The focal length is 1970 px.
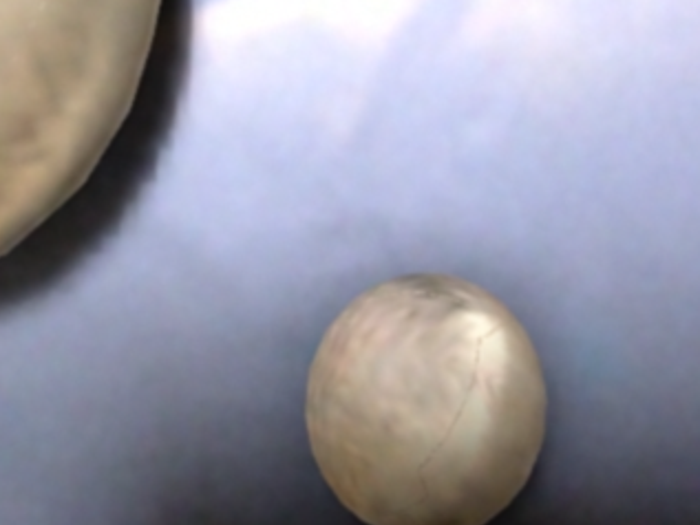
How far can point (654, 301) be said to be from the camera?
0.560 ft

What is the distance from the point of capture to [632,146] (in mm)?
168

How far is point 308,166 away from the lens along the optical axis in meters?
0.170

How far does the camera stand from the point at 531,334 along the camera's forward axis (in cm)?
17.2

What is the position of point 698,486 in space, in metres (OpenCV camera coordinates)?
(0.031, 0.020, 0.174)

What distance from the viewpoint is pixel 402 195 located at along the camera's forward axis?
0.170 m

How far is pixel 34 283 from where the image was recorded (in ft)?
0.570

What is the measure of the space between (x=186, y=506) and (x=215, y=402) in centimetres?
1.0

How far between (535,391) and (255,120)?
0.034 meters

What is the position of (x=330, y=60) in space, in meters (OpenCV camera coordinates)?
(-0.002, -0.017, 0.168)

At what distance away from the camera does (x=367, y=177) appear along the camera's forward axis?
6.70 inches

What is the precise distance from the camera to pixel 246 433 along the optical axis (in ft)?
0.574

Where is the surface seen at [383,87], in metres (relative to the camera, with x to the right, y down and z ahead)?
(0.003, -0.015, 0.169)

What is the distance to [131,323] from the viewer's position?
17.4cm
